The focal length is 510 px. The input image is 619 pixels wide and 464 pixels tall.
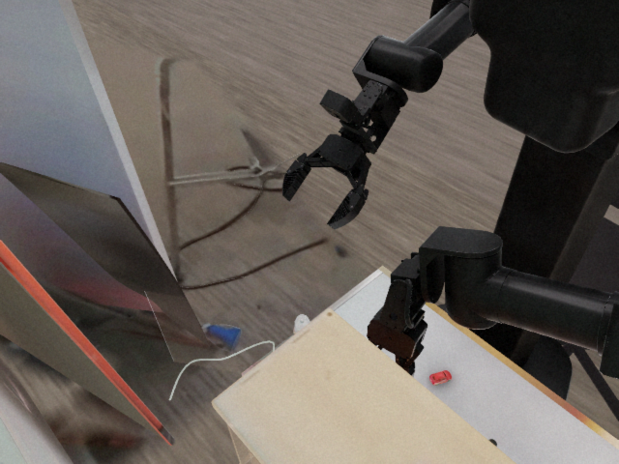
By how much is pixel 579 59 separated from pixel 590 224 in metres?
0.521

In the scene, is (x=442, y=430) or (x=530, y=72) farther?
(x=530, y=72)

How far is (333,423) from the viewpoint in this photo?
25.68 inches

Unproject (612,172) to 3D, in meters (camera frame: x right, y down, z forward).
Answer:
(0.545, -0.107, 0.912)

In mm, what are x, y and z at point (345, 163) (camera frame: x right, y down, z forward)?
(63, -118, 882)

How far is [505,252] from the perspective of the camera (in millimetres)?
1121

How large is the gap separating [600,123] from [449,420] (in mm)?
448

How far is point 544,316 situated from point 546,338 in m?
1.024

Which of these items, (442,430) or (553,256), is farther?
(553,256)

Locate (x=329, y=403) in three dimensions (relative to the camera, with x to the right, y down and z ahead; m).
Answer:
(0.026, 0.227, 0.672)

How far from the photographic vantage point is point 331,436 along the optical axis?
0.641 metres

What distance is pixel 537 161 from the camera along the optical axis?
3.103ft

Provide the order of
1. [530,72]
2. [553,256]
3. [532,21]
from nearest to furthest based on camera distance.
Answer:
[532,21]
[530,72]
[553,256]

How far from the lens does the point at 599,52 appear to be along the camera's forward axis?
0.584 meters

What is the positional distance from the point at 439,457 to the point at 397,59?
643 mm

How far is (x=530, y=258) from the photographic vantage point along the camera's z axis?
1068mm

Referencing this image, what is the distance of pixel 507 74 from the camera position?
72.6cm

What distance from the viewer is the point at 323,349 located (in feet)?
2.392

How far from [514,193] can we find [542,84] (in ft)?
1.219

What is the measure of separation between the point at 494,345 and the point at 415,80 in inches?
29.61

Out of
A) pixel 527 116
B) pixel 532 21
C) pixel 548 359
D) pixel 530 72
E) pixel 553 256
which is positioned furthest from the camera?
pixel 548 359

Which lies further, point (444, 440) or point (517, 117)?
point (517, 117)

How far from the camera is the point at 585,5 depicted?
0.569m
